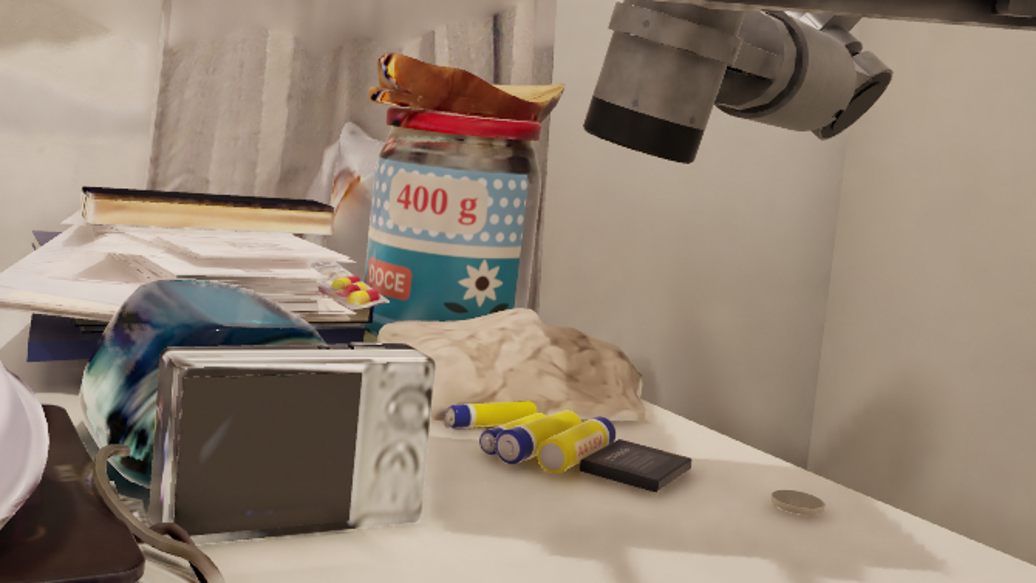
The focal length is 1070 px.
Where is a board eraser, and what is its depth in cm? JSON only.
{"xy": [310, 214], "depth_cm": 62.7}
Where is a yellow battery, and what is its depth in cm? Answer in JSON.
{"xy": [526, 409], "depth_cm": 48.8}
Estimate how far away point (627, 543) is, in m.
0.36
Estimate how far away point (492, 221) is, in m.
0.57
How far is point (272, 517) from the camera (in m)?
0.34
